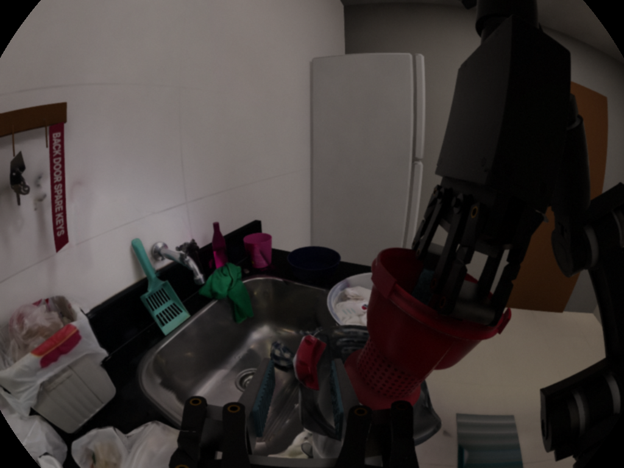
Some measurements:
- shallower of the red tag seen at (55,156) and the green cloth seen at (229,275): the red tag
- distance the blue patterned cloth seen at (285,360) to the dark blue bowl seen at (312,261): 33.5cm
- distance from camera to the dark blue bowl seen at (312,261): 82.6cm
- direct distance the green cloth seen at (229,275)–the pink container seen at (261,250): 13.9cm
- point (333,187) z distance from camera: 132.9cm
